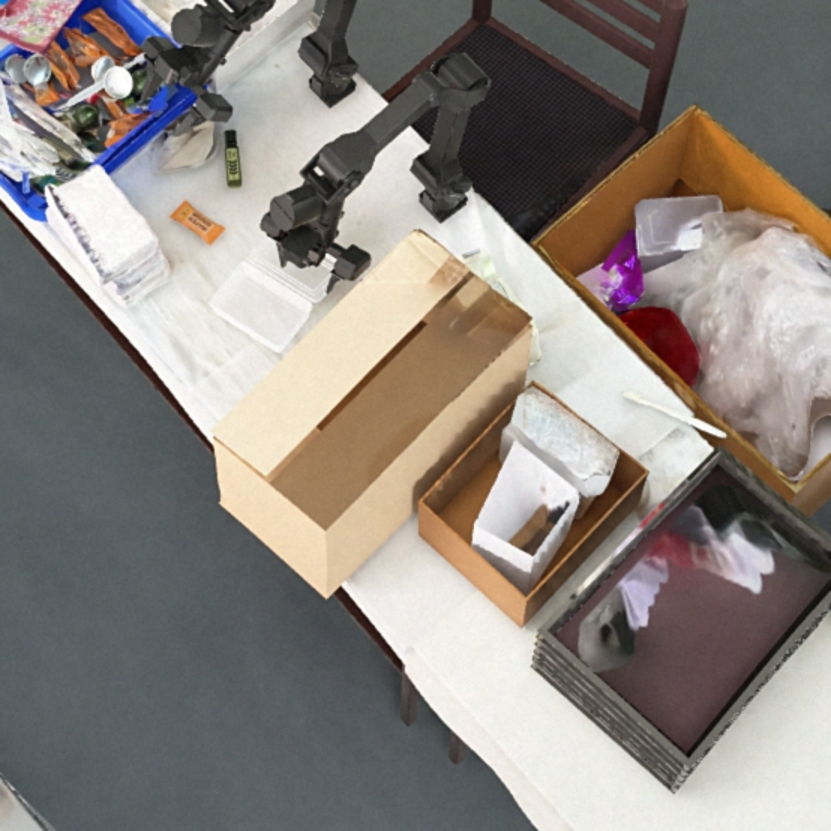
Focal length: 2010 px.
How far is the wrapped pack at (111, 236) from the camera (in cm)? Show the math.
Physical size ≈ 18.6 cm
Edges: (76, 177), (131, 269)
Apparent size = √((131 − 76)² + (269 − 177)²) = 107 px
Distance from the camera = focal length × physical size ÷ apparent size = 2010 × 18.6 ÷ 107 = 349.4 cm
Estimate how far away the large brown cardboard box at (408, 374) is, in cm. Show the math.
Physical size ≈ 55.4 cm
Edges: (252, 531), (494, 289)
Apparent size = √((494 − 252)² + (531 − 289)²) = 342 px
Distance from the camera = focal length × physical size ÷ apparent size = 2010 × 55.4 ÷ 342 = 325.6 cm
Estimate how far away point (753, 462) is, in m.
3.367
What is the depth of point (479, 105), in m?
3.995
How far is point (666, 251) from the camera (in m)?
3.709
